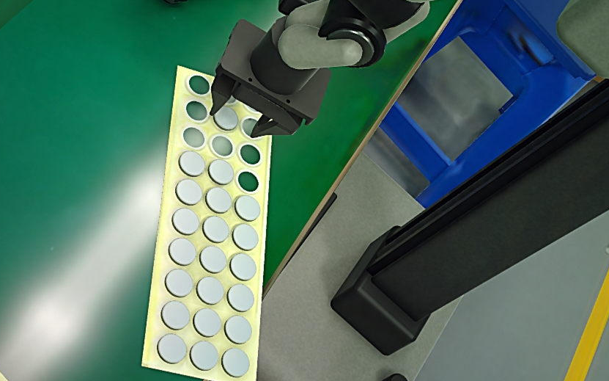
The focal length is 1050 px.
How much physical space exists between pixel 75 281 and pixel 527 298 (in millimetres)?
1417

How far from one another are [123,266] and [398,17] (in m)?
0.329

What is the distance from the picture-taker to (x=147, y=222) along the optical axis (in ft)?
3.184

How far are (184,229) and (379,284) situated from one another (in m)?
0.676

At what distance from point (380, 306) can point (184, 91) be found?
2.164 ft

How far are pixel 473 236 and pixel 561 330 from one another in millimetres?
819

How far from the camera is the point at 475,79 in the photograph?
2369 mm

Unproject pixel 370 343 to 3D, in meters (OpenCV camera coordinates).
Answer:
(0.105, 0.242, 1.666)

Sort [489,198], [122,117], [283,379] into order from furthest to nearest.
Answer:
[283,379], [489,198], [122,117]

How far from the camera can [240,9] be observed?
3.737 feet

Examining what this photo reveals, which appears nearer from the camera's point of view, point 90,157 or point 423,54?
point 90,157

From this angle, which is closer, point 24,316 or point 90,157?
point 24,316

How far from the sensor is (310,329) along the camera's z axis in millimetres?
1625

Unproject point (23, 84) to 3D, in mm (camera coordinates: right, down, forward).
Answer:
(-261, -99, 969)

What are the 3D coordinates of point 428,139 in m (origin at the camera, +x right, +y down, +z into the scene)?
(0.238, -0.099, 2.027)

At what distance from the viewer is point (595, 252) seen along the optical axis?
2.315 m

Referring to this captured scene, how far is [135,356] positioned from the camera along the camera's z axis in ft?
2.977

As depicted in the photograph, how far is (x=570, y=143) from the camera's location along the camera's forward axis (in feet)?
4.133

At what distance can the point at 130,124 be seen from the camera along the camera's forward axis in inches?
39.66

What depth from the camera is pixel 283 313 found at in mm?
1615

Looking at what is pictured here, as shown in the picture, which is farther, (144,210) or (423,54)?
(423,54)

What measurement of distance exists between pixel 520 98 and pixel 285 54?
1038 mm

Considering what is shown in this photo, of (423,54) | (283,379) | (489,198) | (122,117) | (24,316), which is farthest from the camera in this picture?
(283,379)
